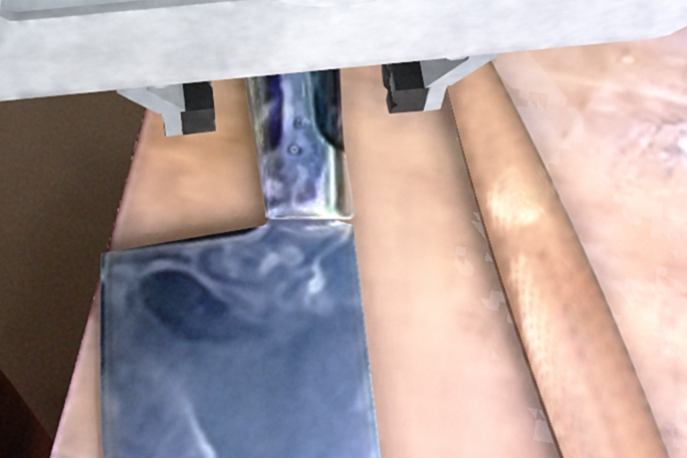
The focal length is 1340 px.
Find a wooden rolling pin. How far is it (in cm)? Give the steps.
Location: (552, 338)
Opposite edges: (519, 342), (609, 308)
Apparent size = sqrt((609 - 519)^2 + (342 - 308)^2) = 96 px
Real size ≈ 2.7 cm
Distance from the camera = focal length * real size / apparent size = 1340 * 2.7 / 96 = 37.7 cm
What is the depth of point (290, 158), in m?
0.396
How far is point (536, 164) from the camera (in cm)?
39.1
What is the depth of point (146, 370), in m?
0.382
